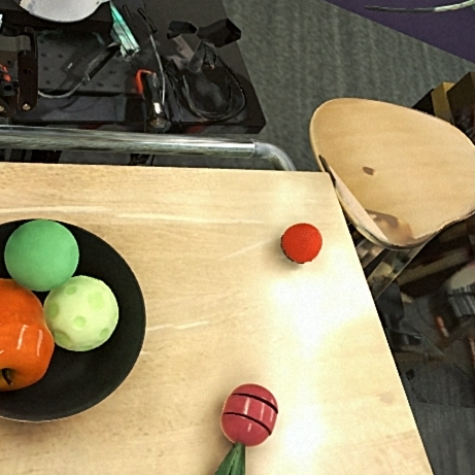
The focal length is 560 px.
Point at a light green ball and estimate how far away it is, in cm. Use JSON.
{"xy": [71, 316], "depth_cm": 45.9}
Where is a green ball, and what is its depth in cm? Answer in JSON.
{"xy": [40, 264], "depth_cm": 44.7}
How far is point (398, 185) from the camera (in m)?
0.890
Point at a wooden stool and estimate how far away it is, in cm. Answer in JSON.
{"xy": [378, 190], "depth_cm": 86.8}
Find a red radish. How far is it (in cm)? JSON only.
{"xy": [253, 403], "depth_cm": 50.1}
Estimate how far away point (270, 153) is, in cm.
75.6
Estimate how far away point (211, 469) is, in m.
0.509
